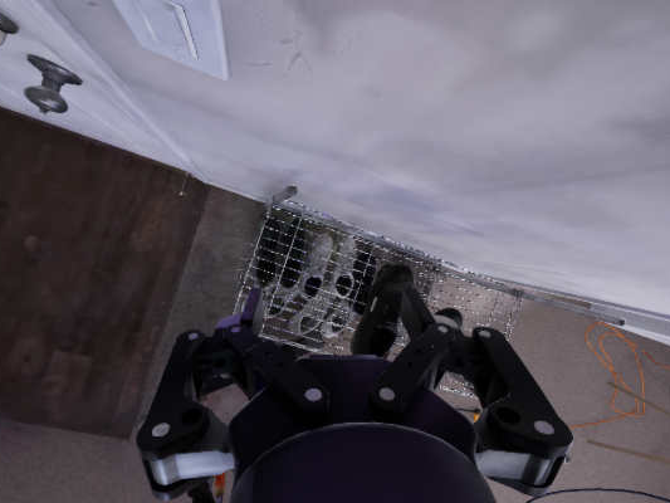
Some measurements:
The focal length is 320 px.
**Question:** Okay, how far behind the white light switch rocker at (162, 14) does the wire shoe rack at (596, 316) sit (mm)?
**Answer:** ~709 millimeters

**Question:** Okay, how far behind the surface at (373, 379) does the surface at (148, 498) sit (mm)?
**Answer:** ~1300 millimeters

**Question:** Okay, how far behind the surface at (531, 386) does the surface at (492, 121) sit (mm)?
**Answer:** ~117 millimeters

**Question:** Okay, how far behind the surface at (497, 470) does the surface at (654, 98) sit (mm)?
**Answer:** ~65 millimeters

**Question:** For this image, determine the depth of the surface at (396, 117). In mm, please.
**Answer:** ~279 millimeters

